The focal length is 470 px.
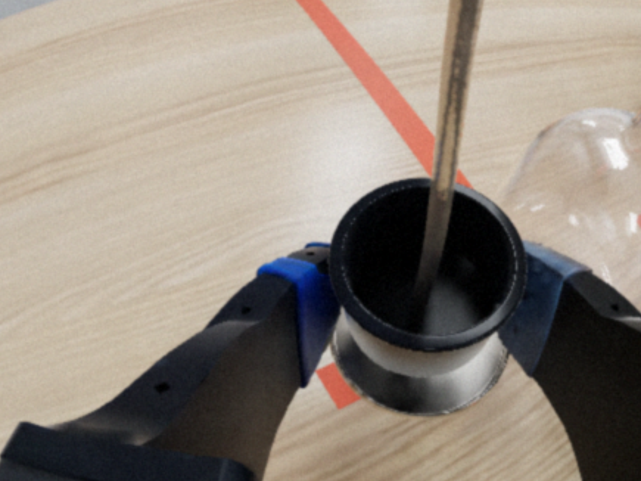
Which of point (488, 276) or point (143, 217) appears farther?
point (143, 217)

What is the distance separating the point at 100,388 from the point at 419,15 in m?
0.35

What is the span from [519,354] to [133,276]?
6.75 inches

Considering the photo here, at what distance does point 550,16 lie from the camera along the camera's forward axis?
386mm

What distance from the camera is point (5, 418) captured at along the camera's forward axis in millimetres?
164

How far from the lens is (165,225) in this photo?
22.4 centimetres

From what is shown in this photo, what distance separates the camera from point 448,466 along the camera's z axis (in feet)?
0.56

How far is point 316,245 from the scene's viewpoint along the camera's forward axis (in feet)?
0.34

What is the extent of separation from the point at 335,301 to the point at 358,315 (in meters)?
0.02

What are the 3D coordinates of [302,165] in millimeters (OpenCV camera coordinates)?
(-10, -40, 250)

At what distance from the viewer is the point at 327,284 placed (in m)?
0.10

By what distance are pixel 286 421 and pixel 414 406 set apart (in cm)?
8.1

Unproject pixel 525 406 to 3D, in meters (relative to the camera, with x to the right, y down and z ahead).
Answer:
(0.089, 0.074, 0.185)

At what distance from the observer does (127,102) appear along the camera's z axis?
271 millimetres

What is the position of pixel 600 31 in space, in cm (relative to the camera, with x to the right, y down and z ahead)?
(28.3, -21.5, 38.7)

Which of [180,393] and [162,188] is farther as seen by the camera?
[162,188]

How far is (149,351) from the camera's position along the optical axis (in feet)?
0.62

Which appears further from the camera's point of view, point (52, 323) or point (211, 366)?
point (52, 323)

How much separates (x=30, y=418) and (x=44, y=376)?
0.02m

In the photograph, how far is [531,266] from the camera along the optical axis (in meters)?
0.09

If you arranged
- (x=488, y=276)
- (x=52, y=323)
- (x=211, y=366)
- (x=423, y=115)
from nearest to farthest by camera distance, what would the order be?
(x=211, y=366) → (x=488, y=276) → (x=52, y=323) → (x=423, y=115)

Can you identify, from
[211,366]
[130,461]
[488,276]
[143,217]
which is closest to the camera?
[130,461]

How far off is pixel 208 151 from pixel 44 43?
0.20m
